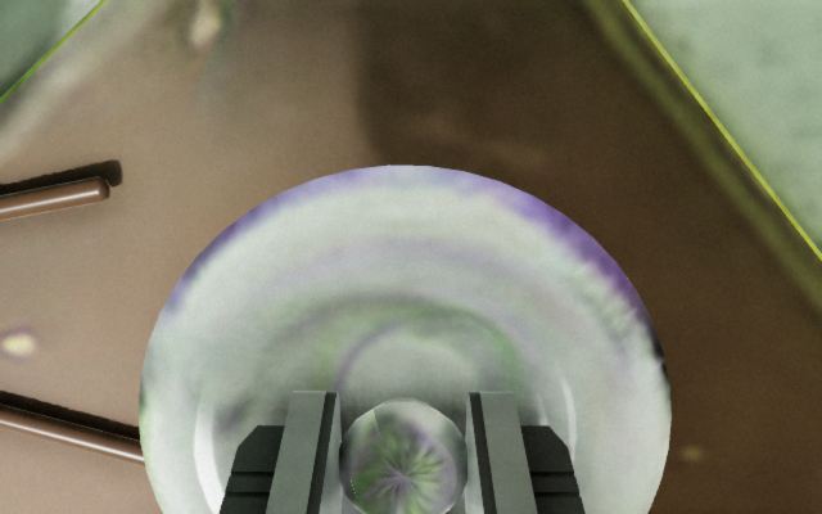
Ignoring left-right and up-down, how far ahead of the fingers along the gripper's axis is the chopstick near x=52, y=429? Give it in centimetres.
About 8.9 centimetres
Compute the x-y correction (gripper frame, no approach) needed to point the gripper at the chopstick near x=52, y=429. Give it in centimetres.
Left 9.5 centimetres; down 6.1 centimetres
